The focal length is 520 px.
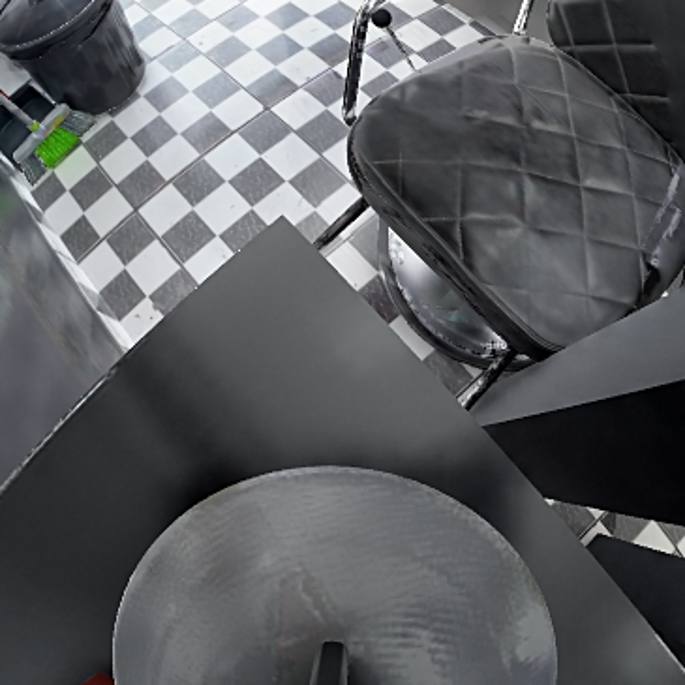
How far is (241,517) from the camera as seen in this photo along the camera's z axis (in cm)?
7.5

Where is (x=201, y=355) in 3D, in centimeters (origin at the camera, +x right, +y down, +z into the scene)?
(-3.7, 0.3, 13.3)

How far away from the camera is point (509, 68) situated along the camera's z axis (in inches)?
29.28

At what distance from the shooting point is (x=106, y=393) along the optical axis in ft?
0.432

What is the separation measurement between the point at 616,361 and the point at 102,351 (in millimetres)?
904

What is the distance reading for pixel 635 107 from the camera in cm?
73.7

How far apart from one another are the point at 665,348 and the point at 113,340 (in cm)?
108.4

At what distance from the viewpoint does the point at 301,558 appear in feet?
0.231

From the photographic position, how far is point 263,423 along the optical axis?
129mm

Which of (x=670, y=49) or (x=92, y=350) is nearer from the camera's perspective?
(x=670, y=49)

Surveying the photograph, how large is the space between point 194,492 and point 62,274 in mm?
1163

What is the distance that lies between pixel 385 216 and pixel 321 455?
0.641m

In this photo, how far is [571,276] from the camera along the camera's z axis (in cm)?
66.2

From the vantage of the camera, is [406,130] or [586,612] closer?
[586,612]

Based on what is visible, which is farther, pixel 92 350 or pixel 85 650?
pixel 92 350

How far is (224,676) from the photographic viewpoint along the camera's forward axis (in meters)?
0.064

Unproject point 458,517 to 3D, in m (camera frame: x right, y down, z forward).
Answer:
(0.018, 0.027, 0.075)
